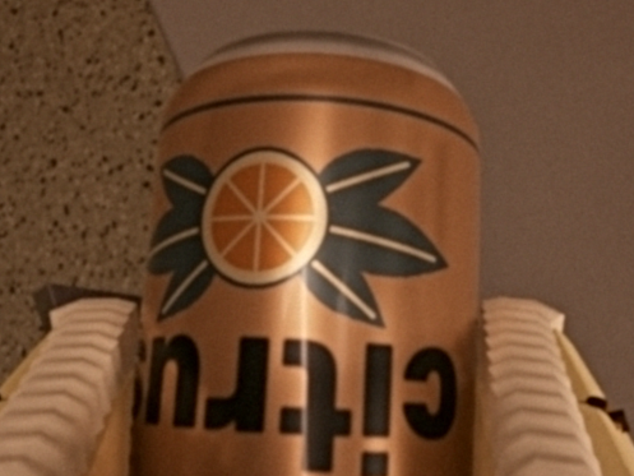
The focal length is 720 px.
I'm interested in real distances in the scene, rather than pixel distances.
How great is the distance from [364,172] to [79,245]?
1406 mm

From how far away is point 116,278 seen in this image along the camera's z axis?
4.557 ft

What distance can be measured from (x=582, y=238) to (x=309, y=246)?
5.01 inches

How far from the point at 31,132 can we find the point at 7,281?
31.5 centimetres

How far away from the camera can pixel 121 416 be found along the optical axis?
12.3 centimetres

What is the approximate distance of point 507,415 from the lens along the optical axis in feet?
0.32

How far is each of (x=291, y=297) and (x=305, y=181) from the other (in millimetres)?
19

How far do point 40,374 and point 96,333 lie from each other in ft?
0.05

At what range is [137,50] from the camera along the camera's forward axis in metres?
1.46

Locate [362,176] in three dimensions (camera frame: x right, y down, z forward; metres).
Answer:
(0.008, -0.010, 0.117)

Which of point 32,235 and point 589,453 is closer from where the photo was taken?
point 589,453

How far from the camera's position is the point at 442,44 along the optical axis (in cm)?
24.2

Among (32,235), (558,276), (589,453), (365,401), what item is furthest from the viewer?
(32,235)

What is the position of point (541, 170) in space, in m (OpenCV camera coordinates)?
(0.069, -0.021, 0.221)

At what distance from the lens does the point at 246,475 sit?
10.7 centimetres

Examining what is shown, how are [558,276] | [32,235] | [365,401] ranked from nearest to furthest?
1. [365,401]
2. [558,276]
3. [32,235]

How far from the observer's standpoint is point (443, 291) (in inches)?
4.75

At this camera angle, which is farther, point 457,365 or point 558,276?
point 558,276

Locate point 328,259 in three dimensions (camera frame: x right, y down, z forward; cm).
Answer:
(0.2, 0.3, 11.3)

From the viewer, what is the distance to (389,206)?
0.12 m

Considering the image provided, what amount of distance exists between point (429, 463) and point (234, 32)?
0.21 metres

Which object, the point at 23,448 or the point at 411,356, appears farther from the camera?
the point at 411,356

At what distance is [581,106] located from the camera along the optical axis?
219 mm
